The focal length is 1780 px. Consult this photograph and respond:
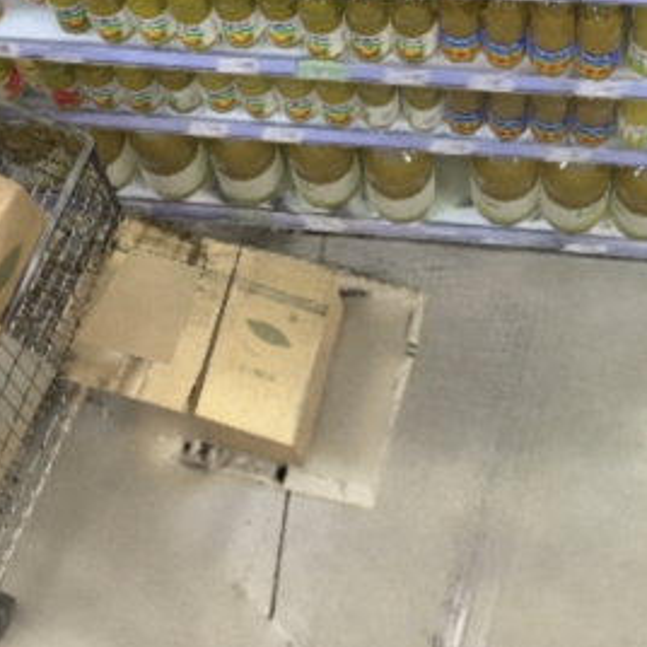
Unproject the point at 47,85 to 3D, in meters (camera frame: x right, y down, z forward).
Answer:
(-0.564, -0.484, 3.634)

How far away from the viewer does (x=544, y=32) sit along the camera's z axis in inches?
124.83

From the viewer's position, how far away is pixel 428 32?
10.678 ft

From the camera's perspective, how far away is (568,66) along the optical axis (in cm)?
330.0

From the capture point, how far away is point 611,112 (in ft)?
11.45

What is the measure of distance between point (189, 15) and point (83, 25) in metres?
0.25

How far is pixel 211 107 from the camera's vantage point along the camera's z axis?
12.093 ft

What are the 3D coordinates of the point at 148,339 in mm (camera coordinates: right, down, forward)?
(-370, 33, 3752)

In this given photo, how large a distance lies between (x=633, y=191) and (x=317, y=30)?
0.82 metres

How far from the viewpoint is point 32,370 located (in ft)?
11.38

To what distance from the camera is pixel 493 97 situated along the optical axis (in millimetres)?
3481

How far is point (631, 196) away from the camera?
370.8 cm

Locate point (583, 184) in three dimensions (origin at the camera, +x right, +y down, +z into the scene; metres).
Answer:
(0.535, -0.286, 3.691)

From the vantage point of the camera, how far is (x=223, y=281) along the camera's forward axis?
149.54 inches
